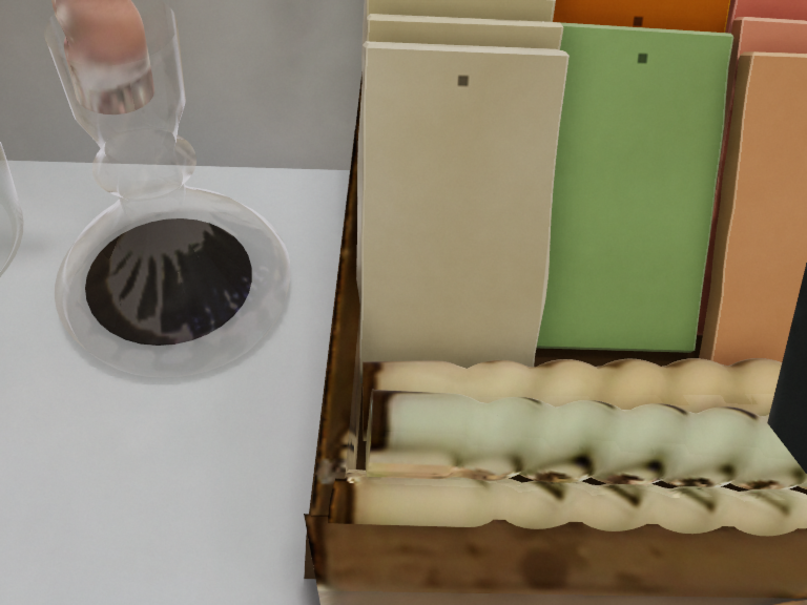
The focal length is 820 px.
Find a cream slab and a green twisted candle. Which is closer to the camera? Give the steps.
Cream slab: at (470, 236), depth ≈ 21.6 cm
Green twisted candle: at (397, 420), depth ≈ 19.3 cm
Comparison: 19.3 < 21.6
Closer: green twisted candle
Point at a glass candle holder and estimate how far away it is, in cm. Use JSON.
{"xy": [222, 295], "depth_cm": 26.1}
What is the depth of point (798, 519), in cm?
19.7
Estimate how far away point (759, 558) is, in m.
0.193
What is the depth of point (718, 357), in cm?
23.5
